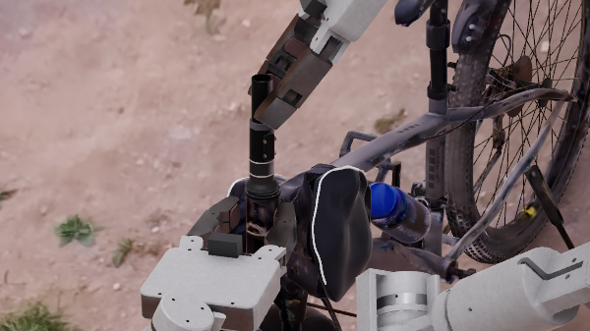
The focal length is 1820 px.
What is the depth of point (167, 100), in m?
4.05
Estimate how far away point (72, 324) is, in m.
3.64
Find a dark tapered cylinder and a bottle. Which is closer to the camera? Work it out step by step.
Dark tapered cylinder: pixel (268, 182), depth ≈ 248.1 cm
Bottle: pixel (415, 219), depth ≈ 288.6 cm
Comparison: 248.1 < 288.6
Closer: dark tapered cylinder
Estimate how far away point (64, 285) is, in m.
3.73
